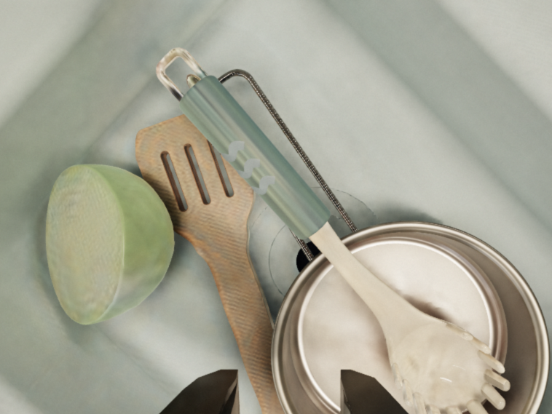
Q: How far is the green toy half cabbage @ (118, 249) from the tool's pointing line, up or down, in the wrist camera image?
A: I'd say 4.3 cm up.
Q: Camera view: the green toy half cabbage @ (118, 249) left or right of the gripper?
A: The answer is left.
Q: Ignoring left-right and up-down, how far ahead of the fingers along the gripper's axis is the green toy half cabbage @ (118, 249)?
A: Looks like 2.1 cm.
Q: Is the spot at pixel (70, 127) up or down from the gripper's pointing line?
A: In the gripper frame, pointing straight at the spot at pixel (70, 127) requires the gripper to move up.
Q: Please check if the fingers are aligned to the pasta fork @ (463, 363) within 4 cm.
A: no
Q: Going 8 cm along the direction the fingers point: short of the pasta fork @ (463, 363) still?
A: no
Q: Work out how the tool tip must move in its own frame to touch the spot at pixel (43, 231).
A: Move the gripper 10.9 cm to the left, 4.5 cm up and 6.5 cm forward.
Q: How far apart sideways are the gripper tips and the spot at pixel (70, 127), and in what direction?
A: 8.0 cm to the left to line up with the spot at pixel (70, 127).
